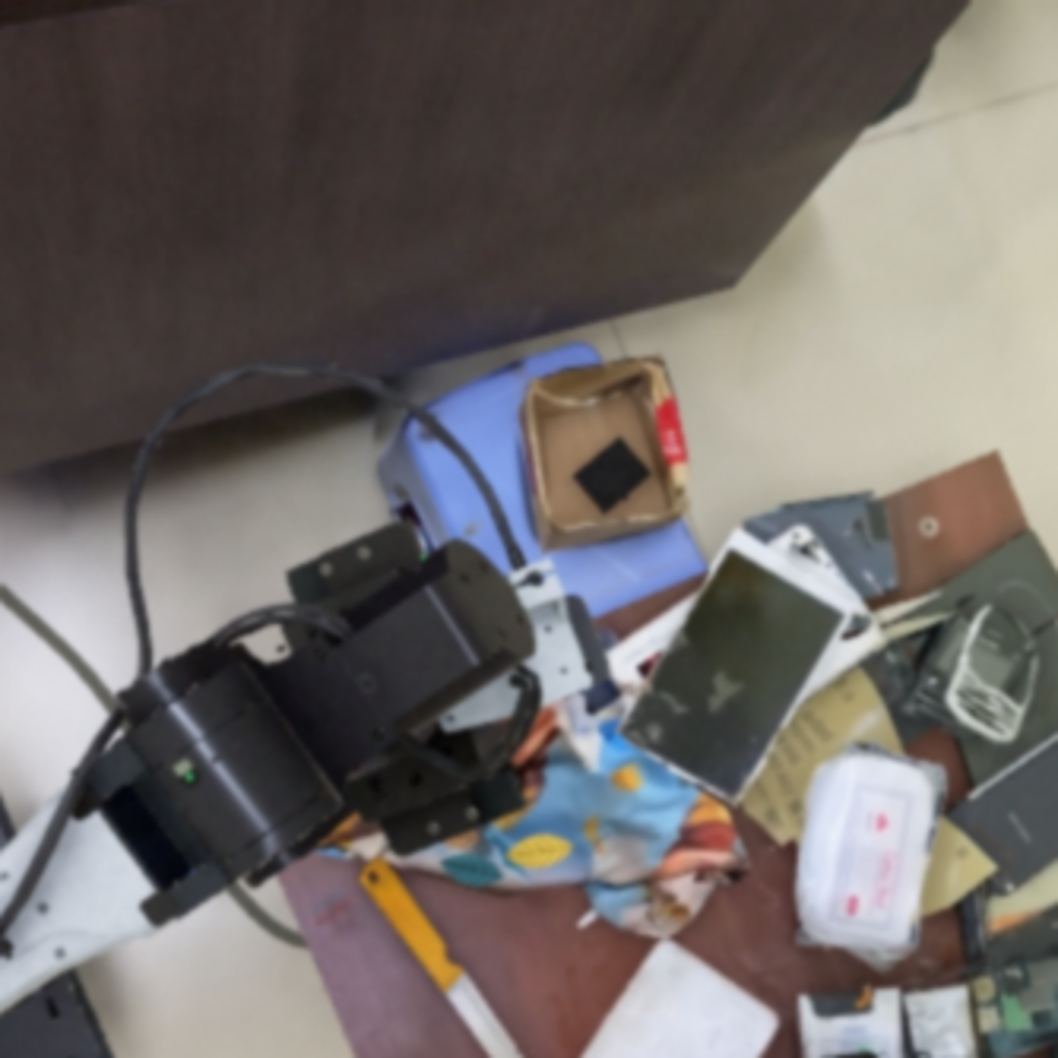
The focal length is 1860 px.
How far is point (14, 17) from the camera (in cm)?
64.5
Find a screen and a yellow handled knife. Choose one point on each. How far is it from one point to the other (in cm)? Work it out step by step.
Screen: pixel (749, 657), depth: about 127.8 cm
Yellow handled knife: pixel (498, 1050), depth: about 122.2 cm
Offset in the image plane: about 30.4 cm
Depth offset = 127.8 - 122.2 = 5.6 cm
Straight-line distance = sqrt(offset in the image plane^2 + depth offset^2) = sqrt(30.4^2 + 5.6^2) = 30.9 cm
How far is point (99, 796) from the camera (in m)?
0.662
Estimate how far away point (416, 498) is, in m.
1.325
